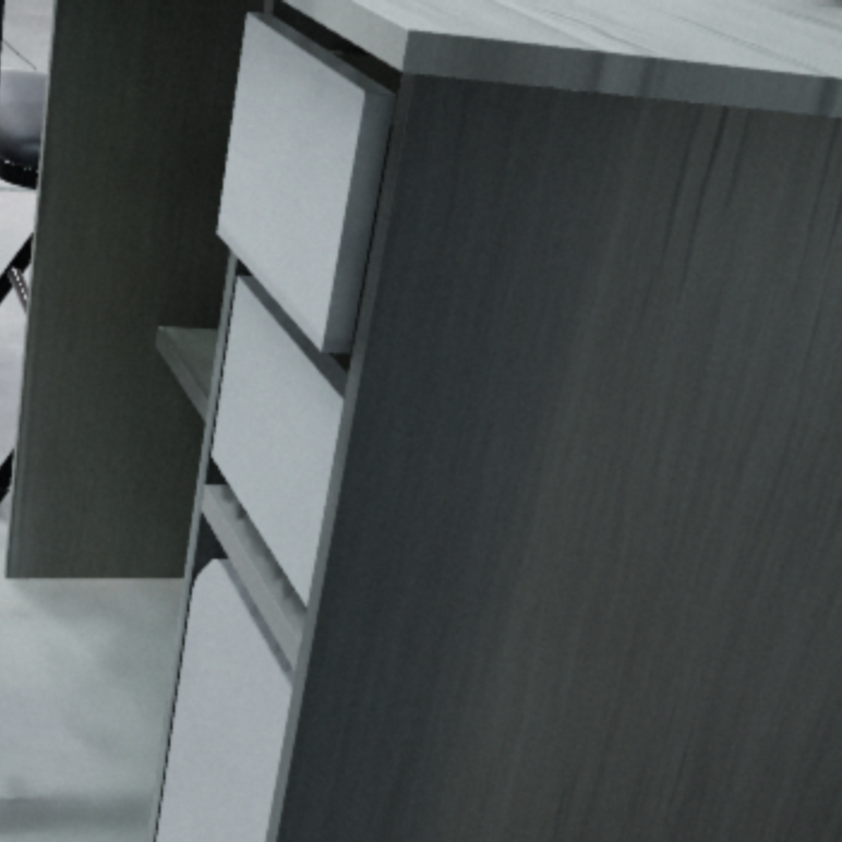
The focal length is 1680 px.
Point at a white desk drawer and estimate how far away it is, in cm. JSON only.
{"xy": [284, 157], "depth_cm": 86.1}
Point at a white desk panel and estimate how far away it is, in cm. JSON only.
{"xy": [224, 701], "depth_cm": 101.5}
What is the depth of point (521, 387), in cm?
83.2
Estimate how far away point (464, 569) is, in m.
0.873
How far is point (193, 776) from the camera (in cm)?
108.0
